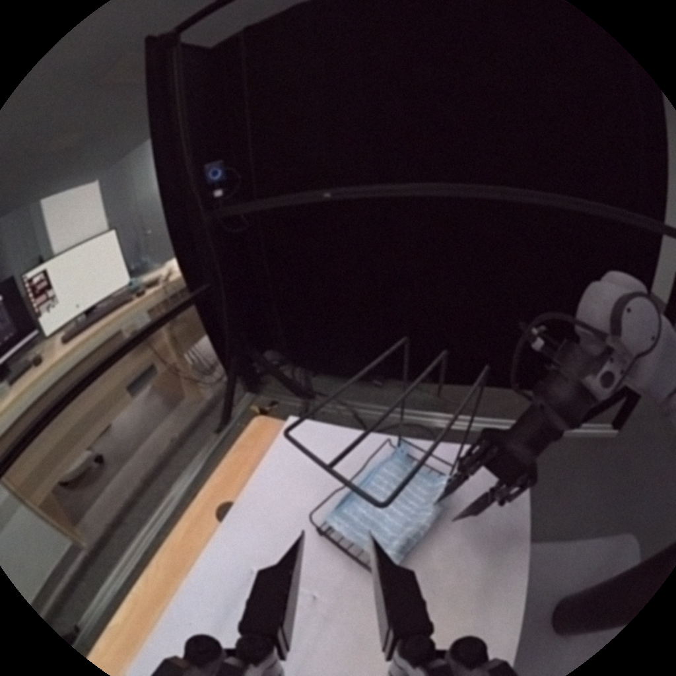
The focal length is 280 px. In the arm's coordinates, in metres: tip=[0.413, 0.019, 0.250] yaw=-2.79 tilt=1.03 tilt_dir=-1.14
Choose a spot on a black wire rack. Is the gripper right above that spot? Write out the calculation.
Black wire rack: at (351, 486)
Where the gripper would land: (366, 596)
Offset right in the image ≈ 0.003 m
Offset up in the image ≈ 0.053 m
Image right, in the arm's axes = (cos(yaw), sin(yaw)) = (cos(-2.79), sin(-2.79)) = (-0.939, -0.344)
Image up, in the arm's axes = (-sin(yaw), cos(yaw)) = (0.344, -0.939)
Move = offset right · image right + offset up · image up = 0.003 · (-0.939, -0.344) + 0.053 · (0.344, -0.939) = (0.015, -0.051) m
New position = tip + move = (0.413, 0.019) + (0.015, -0.051) = (0.428, -0.032) m
Distance to move = √(0.015² + (-0.051)²) = 0.053 m
Lined up (within 0.02 m)? 0.053 ≥ 0.02, so no
